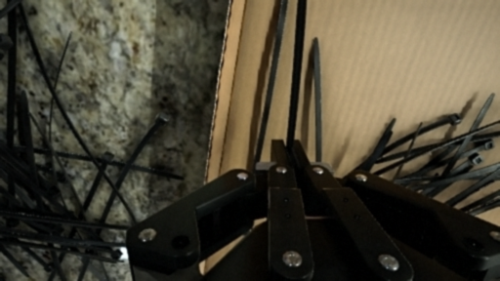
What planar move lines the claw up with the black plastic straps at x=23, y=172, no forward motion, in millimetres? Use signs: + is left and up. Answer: [193, -28]
